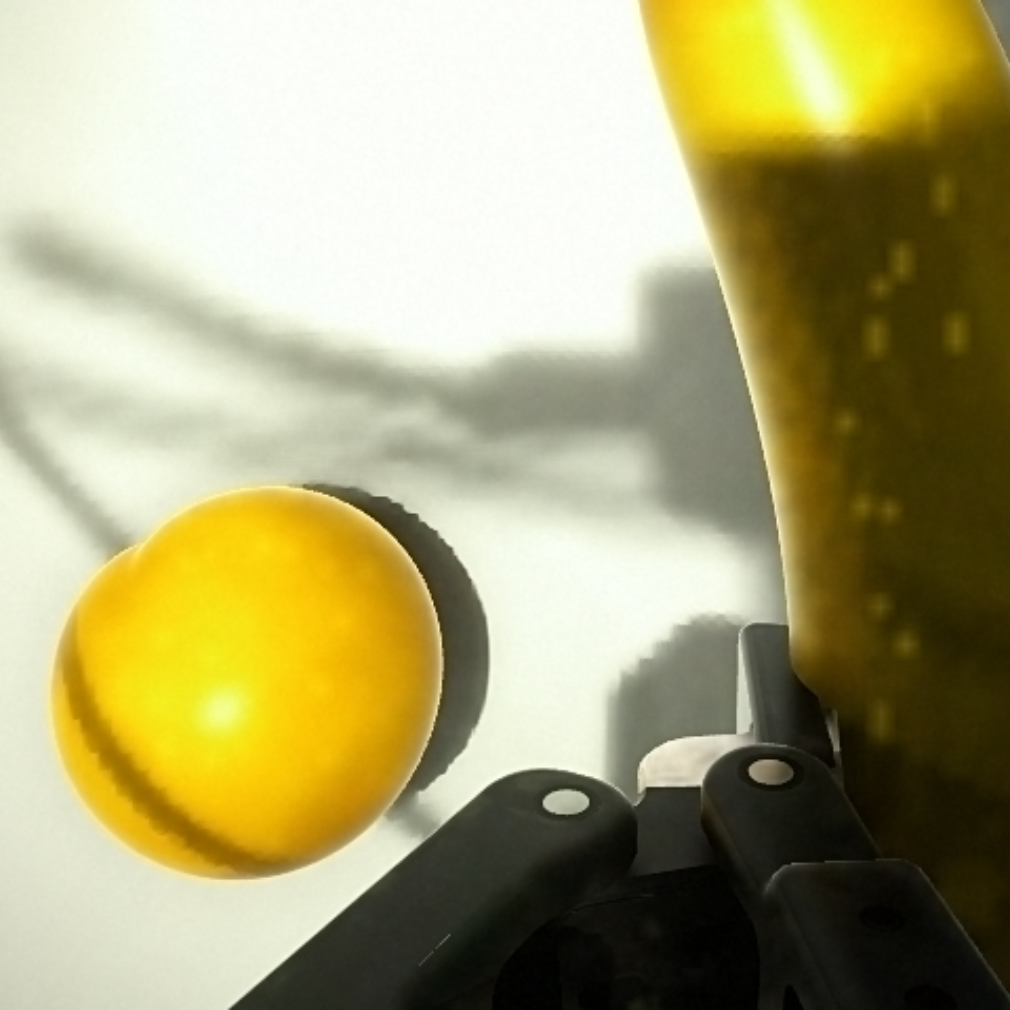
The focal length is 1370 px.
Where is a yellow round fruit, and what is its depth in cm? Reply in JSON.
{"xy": [266, 733], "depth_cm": 19.0}
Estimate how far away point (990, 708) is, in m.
0.134
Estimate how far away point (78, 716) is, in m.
0.198
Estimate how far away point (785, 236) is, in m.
0.126
